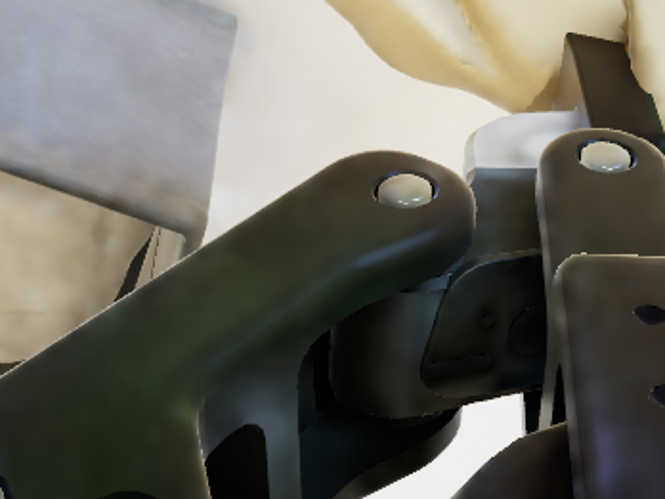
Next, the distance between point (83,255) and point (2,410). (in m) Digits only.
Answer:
0.389
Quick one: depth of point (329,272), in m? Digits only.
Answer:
0.110
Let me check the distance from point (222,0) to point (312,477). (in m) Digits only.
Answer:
0.365
